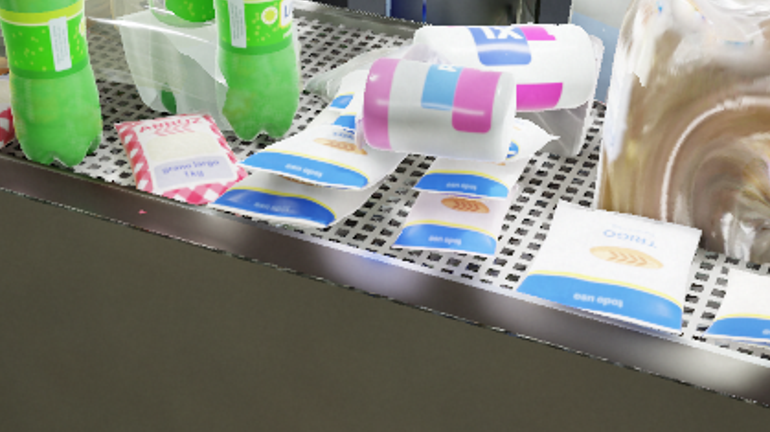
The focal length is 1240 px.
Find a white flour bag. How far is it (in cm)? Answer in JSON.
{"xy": [611, 284], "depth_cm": 119.7}
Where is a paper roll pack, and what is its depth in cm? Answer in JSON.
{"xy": [544, 57], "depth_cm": 134.3}
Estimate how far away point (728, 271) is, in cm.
131.0
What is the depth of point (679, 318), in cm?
116.6
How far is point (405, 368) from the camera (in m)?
1.302
